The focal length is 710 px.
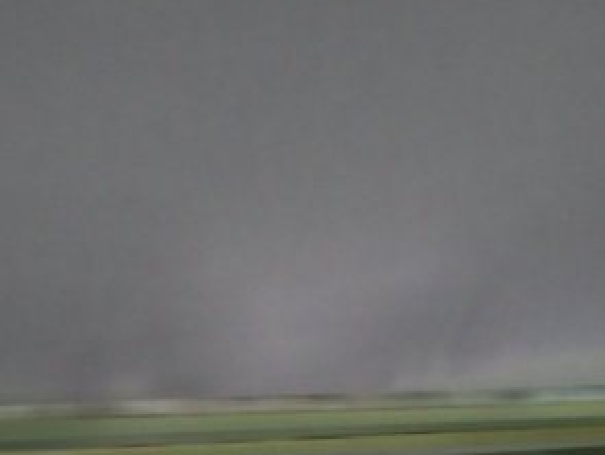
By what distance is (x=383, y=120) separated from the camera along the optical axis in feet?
0.59

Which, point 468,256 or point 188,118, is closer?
point 188,118

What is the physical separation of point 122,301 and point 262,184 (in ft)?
0.18

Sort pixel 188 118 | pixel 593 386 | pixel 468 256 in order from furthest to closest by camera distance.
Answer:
pixel 593 386 → pixel 468 256 → pixel 188 118

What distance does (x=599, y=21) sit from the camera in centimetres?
17.7

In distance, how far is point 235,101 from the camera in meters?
0.17

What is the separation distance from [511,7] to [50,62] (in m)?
0.10

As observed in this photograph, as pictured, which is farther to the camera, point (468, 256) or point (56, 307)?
point (468, 256)

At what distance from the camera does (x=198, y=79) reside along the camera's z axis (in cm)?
16.0

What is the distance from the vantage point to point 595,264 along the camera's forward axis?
23.8cm

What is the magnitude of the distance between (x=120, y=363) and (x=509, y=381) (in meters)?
0.15

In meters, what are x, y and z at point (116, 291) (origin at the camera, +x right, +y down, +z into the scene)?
(-0.052, 0.018, 0.195)

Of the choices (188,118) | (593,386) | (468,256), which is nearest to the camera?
(188,118)

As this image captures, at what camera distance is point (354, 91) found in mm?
172

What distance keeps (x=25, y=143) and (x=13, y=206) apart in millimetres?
19

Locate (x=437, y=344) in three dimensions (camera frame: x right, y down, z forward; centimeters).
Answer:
(4.7, 4.1, 24.8)

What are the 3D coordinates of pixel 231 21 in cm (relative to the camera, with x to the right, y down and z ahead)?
(-1.5, -4.2, 15.4)

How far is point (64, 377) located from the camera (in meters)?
0.21

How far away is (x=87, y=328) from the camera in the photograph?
202 millimetres

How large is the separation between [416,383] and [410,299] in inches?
1.92

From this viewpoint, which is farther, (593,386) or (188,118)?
(593,386)

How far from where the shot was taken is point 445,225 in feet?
0.69

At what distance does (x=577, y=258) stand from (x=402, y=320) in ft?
0.19
